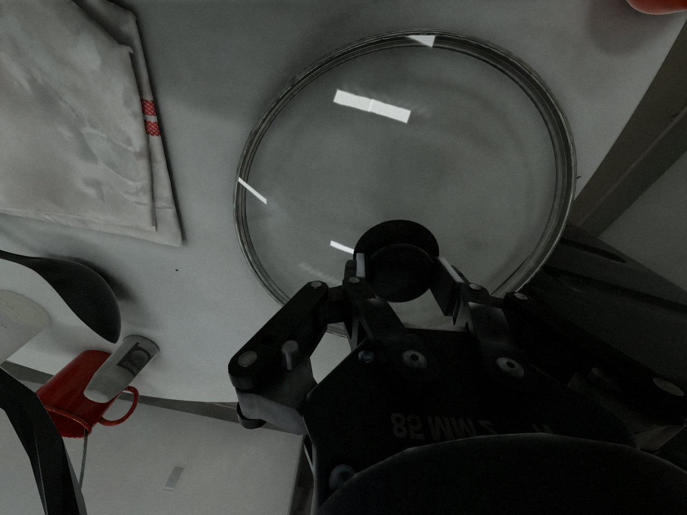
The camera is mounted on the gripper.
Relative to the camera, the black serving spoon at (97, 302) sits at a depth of 0.24 meters.
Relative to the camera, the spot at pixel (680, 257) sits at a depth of 0.66 meters.
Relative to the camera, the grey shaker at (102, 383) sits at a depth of 0.27 meters.
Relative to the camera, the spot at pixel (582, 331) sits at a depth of 0.09 meters.
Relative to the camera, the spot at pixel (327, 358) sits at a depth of 0.32 meters.
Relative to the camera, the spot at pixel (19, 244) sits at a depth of 0.25 meters.
